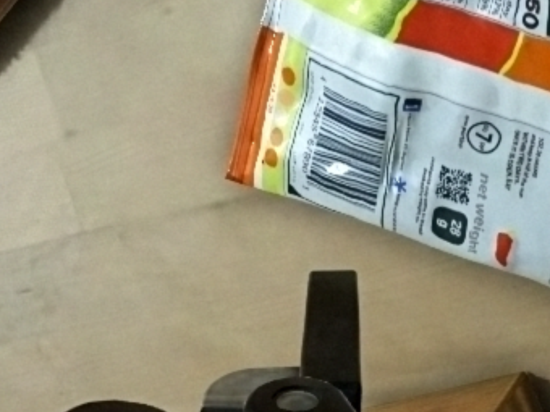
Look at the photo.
Find the depth of the point at (372, 401). Tell me briefly.
Answer: Estimated at 35.8 cm.
how far apart the point at (128, 57) and the point at (372, 401)
Tell me briefly.
Answer: Best guess: 13.9 cm.
What's the depth of the point at (128, 57) in this frame? Tell me briefly.
Answer: Looks like 36.7 cm.
Report the depth value at the point at (177, 222). Tell me briefly.
Answer: 37.6 cm.
depth of the point at (279, 298)
Tell me briefly.
Answer: Its depth is about 36.5 cm.
Is the point at (282, 125) less than 70 cm from the camera? Yes or no?
Answer: Yes.
